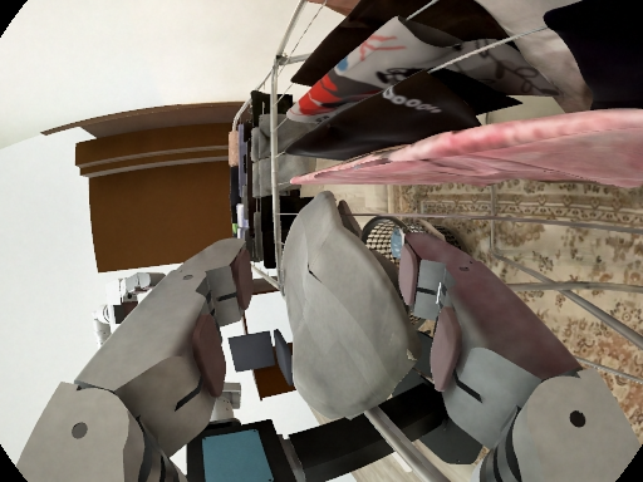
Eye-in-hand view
please estimate depth for the gray cloth at (327, 270)
Give it in centimeters. Number only.
Answer: 23.3
please estimate depth for the metal drying rack at (563, 288)
Give it in centimeters. Number only.
Answer: 34.2
please estimate depth for the black laundry basket at (406, 229)
Give it in centimeters. Number only.
Answer: 78.9
please estimate depth for the pink towel at (496, 146)
Give it in centimeters. Number only.
Answer: 13.2
please estimate depth for the spot at pixel (379, 308)
Give it in centimeters. Number only.
Answer: 19.0
please estimate depth for the spot at pixel (453, 339)
Give it in centimeters. Number only.
Answer: 6.9
